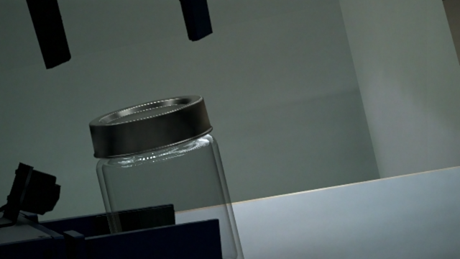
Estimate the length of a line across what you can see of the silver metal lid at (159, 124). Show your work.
Real size ≈ 7.0 cm
Edge pixels: (92, 140), (207, 114)
Size in pixels = √((207 - 92)² + (140 - 114)²) = 118 px
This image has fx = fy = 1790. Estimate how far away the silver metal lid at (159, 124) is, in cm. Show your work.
Distance = focal length · real size / size in pixels = 1790 · 7.0 / 118 = 106.2 cm
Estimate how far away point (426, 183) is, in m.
1.211
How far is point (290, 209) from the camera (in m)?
1.231
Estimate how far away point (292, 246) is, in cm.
111.8
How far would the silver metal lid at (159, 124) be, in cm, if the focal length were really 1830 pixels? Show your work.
Distance = focal length · real size / size in pixels = 1830 · 7.0 / 118 = 108.6 cm
